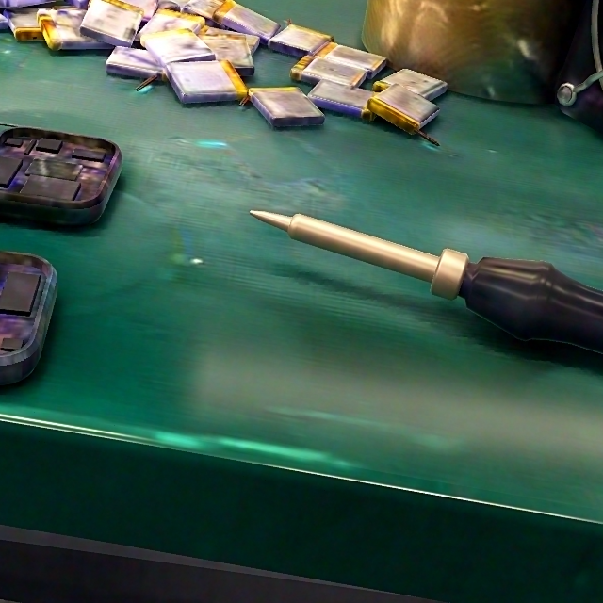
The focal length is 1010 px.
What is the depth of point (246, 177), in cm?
30.6
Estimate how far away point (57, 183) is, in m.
0.272
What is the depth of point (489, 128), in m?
0.363
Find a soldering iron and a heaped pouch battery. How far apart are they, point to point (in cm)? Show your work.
Soldering iron: pixel (521, 290), depth ≈ 23.9 cm
Heaped pouch battery: pixel (118, 32), depth ≈ 37.3 cm
Gap across the image ≈ 14.9 cm
Depth gap = 37.3 − 23.9 = 13.4 cm
Total distance = √(gap across the image² + depth gap²) = √(14.9² + 13.4²) = 20.0 cm
